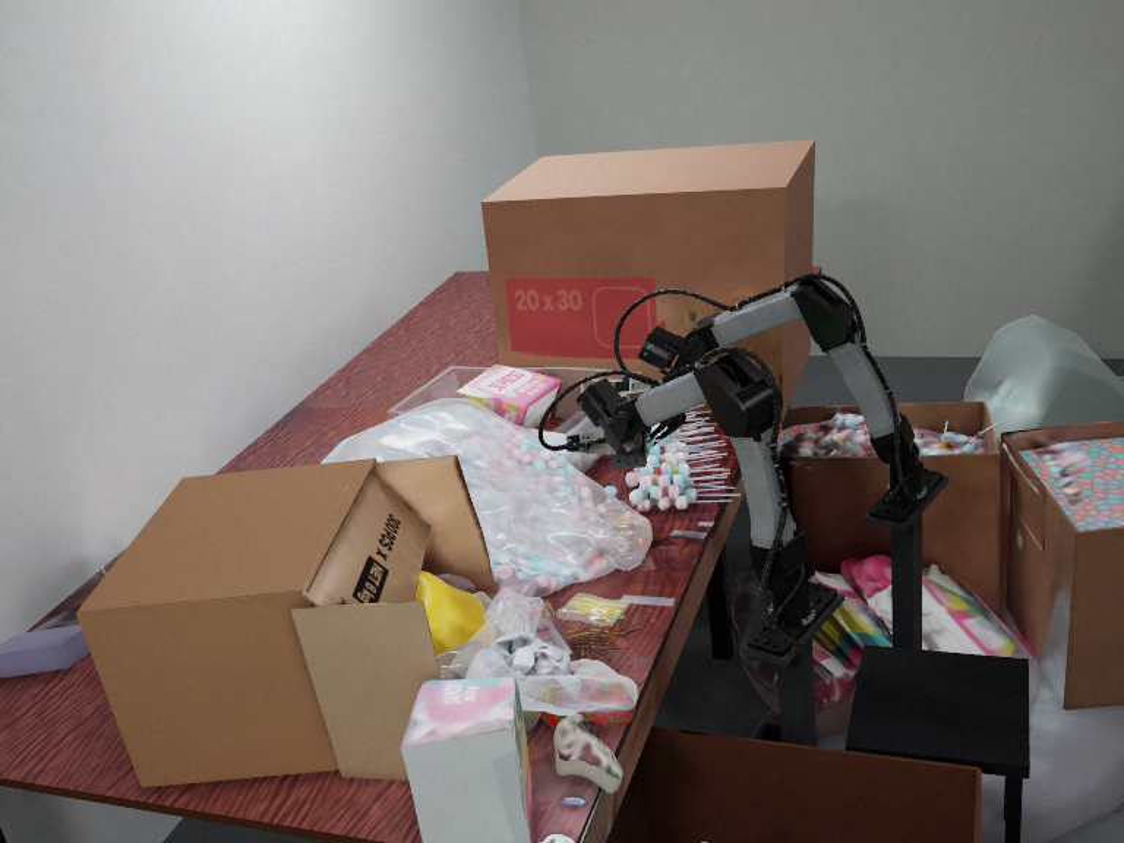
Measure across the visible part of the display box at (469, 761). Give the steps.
Physical size ~ 16.0 cm
Edge pixels: (405, 765), (528, 759)
Apparent size = sqrt((528 - 405)**2 + (765 - 759)**2) = 123 px
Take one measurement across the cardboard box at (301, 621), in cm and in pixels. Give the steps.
Physical size ~ 49.9 cm
Edge pixels: (82, 630), (427, 617)
Apparent size = sqrt((427 - 82)**2 + (630 - 617)**2) = 345 px
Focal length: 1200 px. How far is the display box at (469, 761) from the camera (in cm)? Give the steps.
Distance from the camera = focal length * physical size / apparent size = 1200 * 16.0 / 123 = 156.1 cm
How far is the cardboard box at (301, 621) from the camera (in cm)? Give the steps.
Distance from the camera = focal length * physical size / apparent size = 1200 * 49.9 / 345 = 173.6 cm
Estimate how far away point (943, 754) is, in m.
2.040
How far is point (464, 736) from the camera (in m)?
1.552
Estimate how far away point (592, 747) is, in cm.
170.3
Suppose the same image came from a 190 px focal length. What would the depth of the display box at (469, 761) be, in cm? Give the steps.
Distance from the camera = focal length * physical size / apparent size = 190 * 16.0 / 123 = 24.7 cm
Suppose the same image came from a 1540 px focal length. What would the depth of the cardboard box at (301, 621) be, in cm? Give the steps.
Distance from the camera = focal length * physical size / apparent size = 1540 * 49.9 / 345 = 222.7 cm
